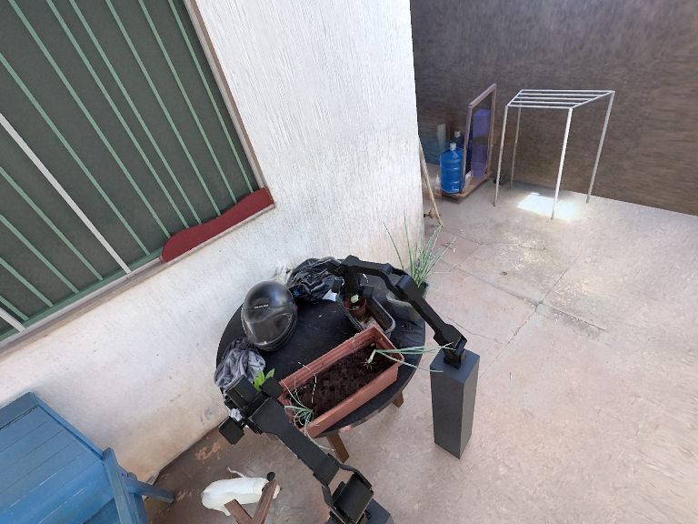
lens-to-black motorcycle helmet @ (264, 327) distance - 1.374 m
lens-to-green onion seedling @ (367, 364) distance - 1.197 m
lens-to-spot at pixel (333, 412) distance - 1.058 m
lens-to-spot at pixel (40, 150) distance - 1.129 m
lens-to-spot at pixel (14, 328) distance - 1.241 m
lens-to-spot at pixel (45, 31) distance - 1.037 m
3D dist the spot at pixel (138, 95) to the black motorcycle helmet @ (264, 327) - 1.026 m
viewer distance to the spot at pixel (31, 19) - 1.009 m
